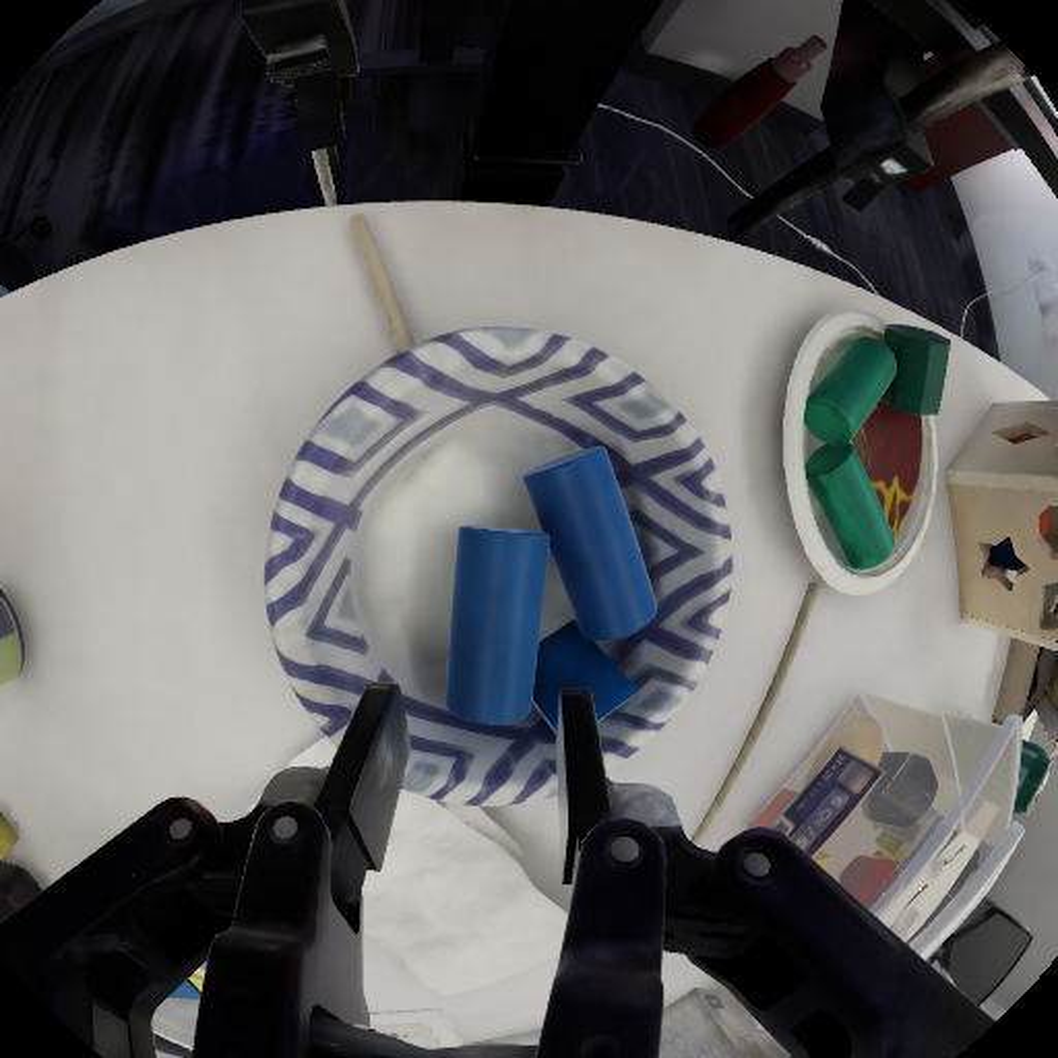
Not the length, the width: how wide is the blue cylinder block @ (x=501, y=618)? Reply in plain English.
1.1 inches or so.
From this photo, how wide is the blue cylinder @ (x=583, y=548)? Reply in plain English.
About 1.1 inches across.
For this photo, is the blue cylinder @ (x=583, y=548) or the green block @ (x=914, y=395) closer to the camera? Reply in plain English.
The blue cylinder, I think.
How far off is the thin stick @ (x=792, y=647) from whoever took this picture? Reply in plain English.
Roughly 8.1 inches from the viewpoint.
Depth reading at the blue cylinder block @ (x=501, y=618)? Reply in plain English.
Roughly 5.3 inches.
